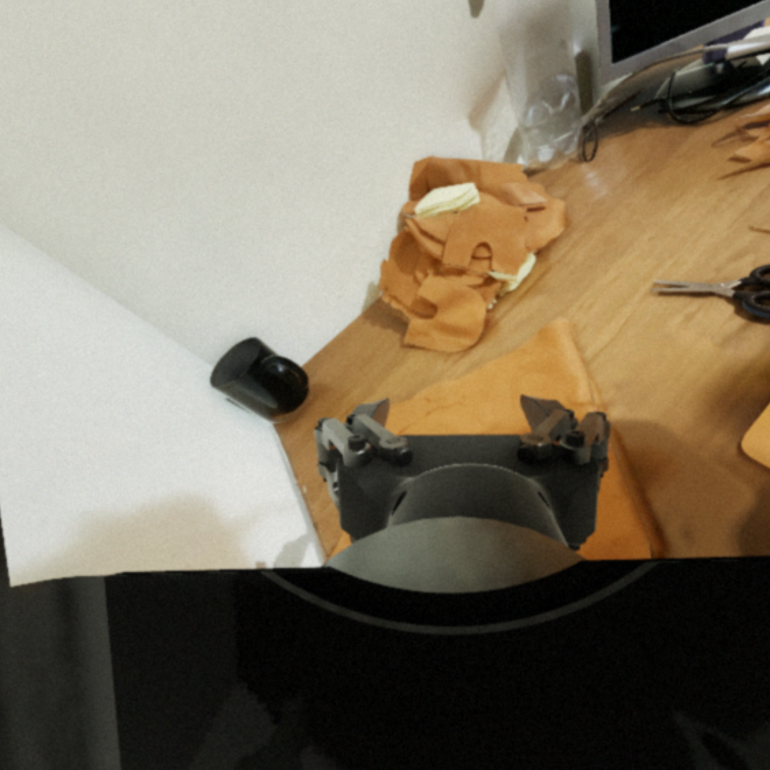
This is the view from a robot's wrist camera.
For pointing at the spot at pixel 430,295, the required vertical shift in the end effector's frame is up.
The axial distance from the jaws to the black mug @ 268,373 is 20.9 centimetres.
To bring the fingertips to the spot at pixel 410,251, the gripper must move 5.8 centimetres to the left, 13.5 centimetres up and 32.4 centimetres forward.
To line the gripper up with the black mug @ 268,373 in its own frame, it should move 23.8 centimetres to the left and 3.3 centimetres down.
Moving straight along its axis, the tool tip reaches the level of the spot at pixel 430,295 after 24.5 centimetres.
